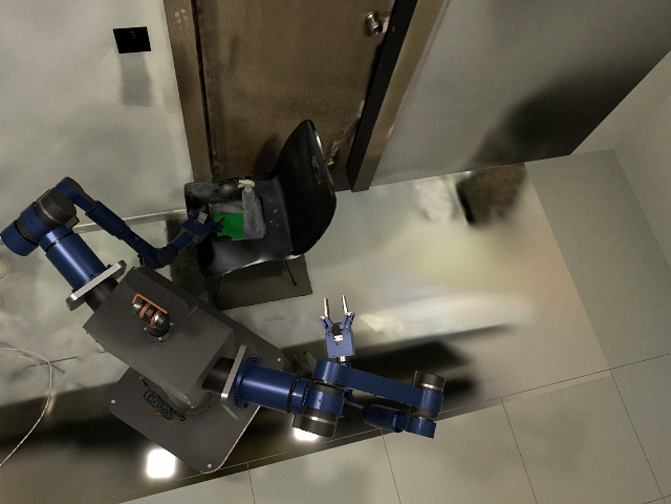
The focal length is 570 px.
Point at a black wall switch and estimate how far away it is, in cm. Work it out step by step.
Pixel: (141, 38)
Endpoints: (115, 41), (148, 38)
Size in the image = sqrt((148 - 115)**2 + (41 - 38)**2) = 33 px
Real size ~ 9.6 cm
Depth = focal length * real size / size in the image = 570 * 9.6 / 33 = 165.8 cm
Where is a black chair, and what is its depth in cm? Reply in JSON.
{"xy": [284, 195], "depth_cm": 237.3}
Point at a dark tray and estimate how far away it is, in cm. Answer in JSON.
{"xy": [256, 226], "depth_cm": 233.3}
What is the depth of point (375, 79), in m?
2.322
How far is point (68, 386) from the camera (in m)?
2.428
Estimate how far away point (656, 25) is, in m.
2.304
